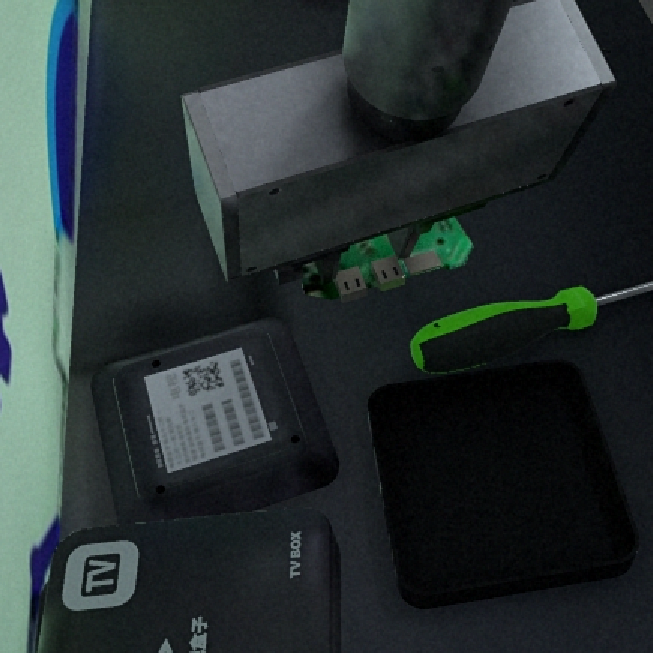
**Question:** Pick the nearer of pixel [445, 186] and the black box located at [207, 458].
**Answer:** pixel [445, 186]

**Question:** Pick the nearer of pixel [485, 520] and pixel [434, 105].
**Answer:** pixel [434, 105]

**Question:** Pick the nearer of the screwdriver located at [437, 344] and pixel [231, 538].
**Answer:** pixel [231, 538]

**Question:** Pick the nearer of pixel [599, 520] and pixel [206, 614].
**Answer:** pixel [206, 614]

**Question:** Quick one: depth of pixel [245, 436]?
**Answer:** roughly 49.9 centimeters

